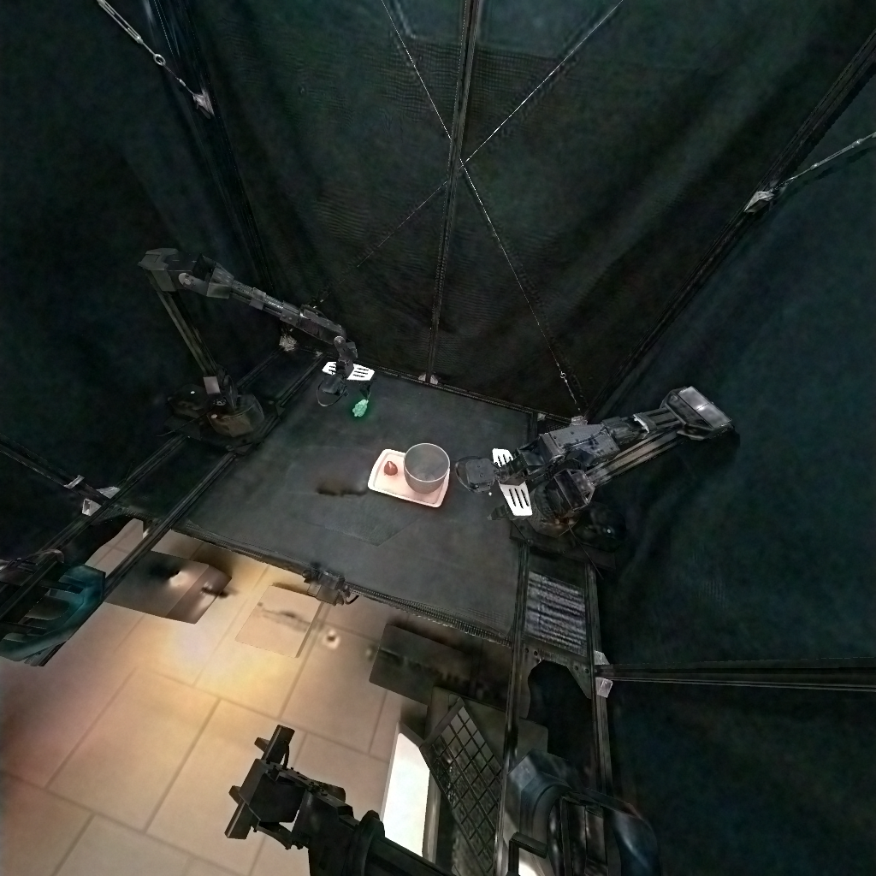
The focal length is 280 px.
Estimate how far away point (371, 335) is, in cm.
104.7
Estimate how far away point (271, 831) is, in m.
0.319
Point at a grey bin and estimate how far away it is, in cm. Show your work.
Position in the image: (427, 460)
Edges: (426, 443), (426, 493)
Apparent size = 493 - 443 = 50 px
True size ~ 13.9 cm
Distance from the camera = focal length * true size / apparent size = 280 * 13.9 / 50 = 77.8 cm
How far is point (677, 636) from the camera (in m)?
0.475
